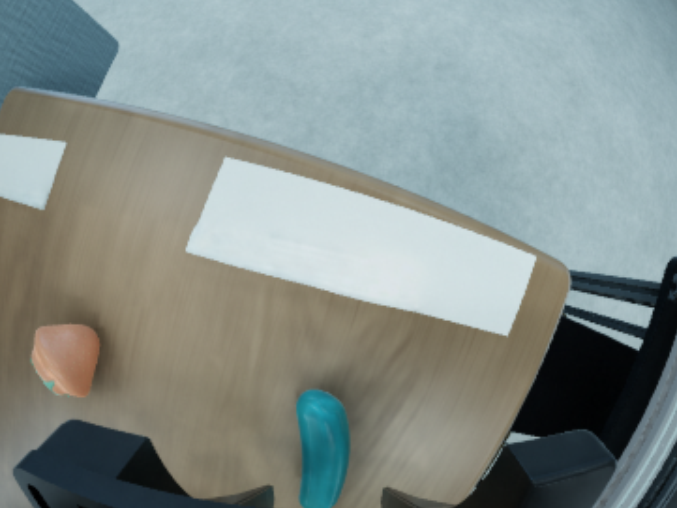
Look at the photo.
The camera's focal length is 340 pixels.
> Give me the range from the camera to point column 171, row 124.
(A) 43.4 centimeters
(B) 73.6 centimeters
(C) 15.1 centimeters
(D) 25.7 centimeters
(C)
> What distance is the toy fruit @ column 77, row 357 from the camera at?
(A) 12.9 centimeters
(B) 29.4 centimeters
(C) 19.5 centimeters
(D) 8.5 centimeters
(A)
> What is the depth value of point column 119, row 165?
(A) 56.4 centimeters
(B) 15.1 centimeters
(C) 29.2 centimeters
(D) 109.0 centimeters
(B)
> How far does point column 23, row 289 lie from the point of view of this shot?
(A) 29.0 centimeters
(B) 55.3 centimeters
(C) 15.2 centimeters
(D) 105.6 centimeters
(C)
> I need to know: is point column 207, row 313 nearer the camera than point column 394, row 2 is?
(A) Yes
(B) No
(A)
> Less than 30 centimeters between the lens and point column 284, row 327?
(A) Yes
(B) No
(A)
